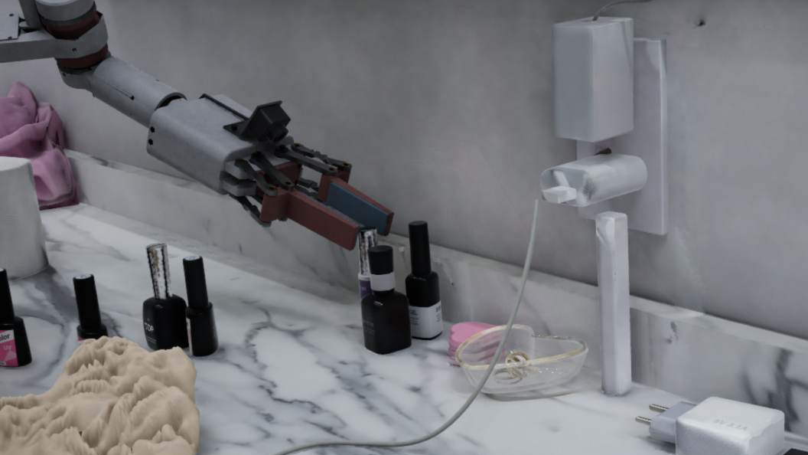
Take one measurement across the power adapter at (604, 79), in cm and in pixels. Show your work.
Real size ≈ 5.3 cm
Edges: (552, 79), (633, 79)
Size in pixels = 633 - 552 = 81 px
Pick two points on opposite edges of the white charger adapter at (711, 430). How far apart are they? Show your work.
Real size ≈ 8.0 cm
Edges: (651, 418), (783, 446)
Size in pixels = √((783 - 651)² + (446 - 418)²) = 135 px
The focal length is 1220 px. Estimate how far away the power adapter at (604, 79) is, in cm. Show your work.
Depth = focal length × real size / size in pixels = 1220 × 5.3 / 81 = 79.8 cm
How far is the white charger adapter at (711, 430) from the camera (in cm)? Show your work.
Depth = focal length × real size / size in pixels = 1220 × 8.0 / 135 = 72.3 cm
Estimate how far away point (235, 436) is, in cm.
80.0
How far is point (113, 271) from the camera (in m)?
1.19
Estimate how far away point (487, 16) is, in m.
0.90
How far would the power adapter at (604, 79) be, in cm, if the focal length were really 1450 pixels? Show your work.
Depth = focal length × real size / size in pixels = 1450 × 5.3 / 81 = 94.9 cm
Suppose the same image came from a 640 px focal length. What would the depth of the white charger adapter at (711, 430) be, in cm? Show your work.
Depth = focal length × real size / size in pixels = 640 × 8.0 / 135 = 37.9 cm
